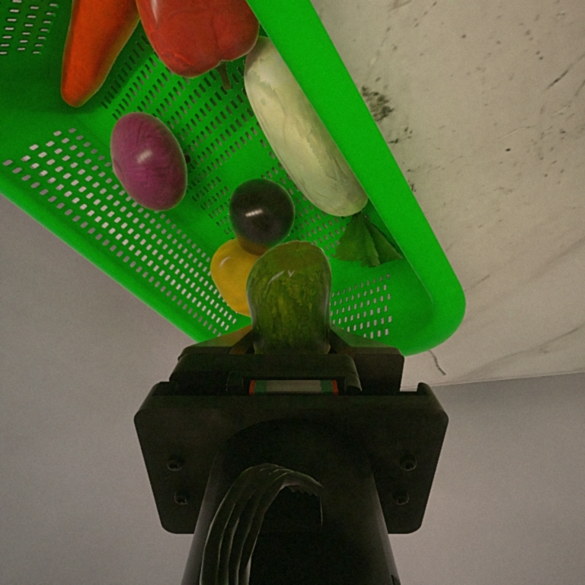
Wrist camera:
distance camera the green plastic basket near <317, 70>
In centimetres, please. A rough figure will do. Tell me briefly. The green plastic basket near <317, 70> sits about 13 centimeters away.
From this vantage point, how far off is the dark avocado near <261, 206>? In centimetres, please. A rough figure will do. Tell me briefly. Roughly 24 centimeters from the viewpoint.
Does the spot at <279, 111> appear closer to the camera than the purple onion near <162, 169> in this picture? Yes
Which of the spot at <282, 247> and the spot at <248, 105> is at the front, depth-wise? Tell me briefly. Closer: the spot at <282, 247>
For this image, determine the depth of the spot at <240, 417>. In centimetres, please. A rough figure will do. Tell me briefly. The depth is 10 centimeters.
If I'm looking through this camera, how far away is the spot at <68, 166>? In centimetres, please. A rough figure will do. Tell me briefly. 26 centimeters.
Please report the distance between the lens and the spot at <384, 111>. In centimetres, please. A rough figure will do. Tell me briefly. Looks like 22 centimeters.
What is the distance between the camera and the spot at <560, 117>? In centimetres, please. A rough figure will do. Tell me briefly. Roughly 20 centimeters.
